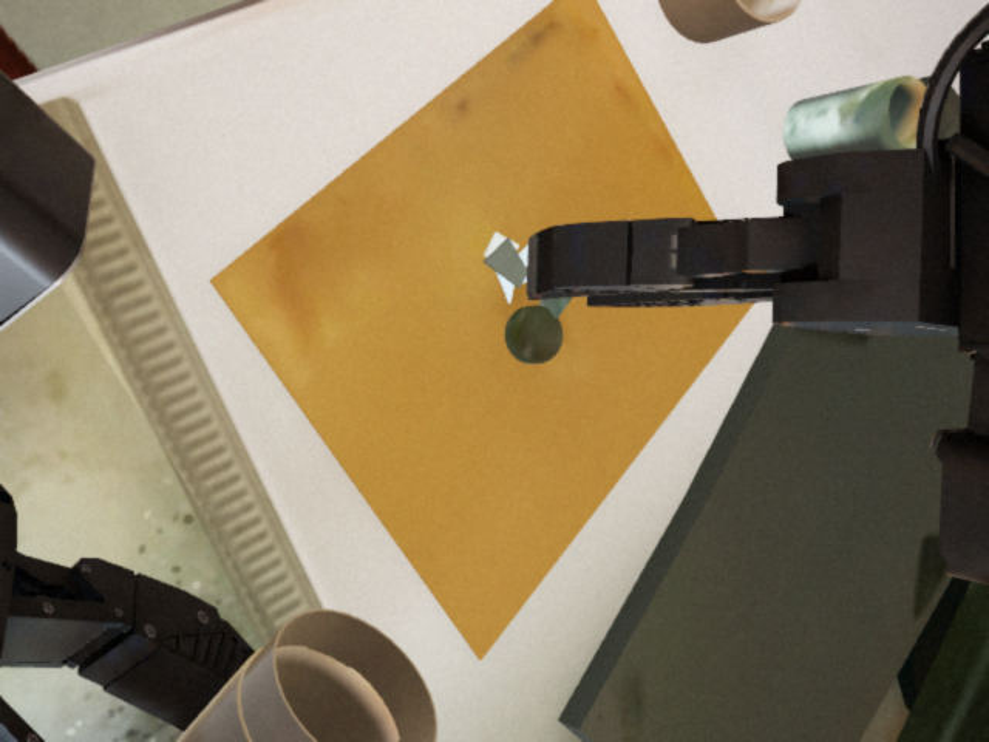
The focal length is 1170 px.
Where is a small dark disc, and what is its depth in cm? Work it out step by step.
Position in the image: (527, 325)
Edges: (533, 306), (533, 364)
Apparent span = 364 - 306 = 58 px
Real span: about 2.6 cm
Distance = focal length * real span / apparent span = 1170 * 2.6 / 58 = 52.4 cm
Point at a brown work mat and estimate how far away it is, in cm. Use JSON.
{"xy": [377, 319], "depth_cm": 48.3}
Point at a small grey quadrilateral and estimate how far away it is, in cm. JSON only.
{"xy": [506, 254], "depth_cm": 51.1}
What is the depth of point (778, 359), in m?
0.591
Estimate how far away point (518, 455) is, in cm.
52.2
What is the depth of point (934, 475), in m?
0.657
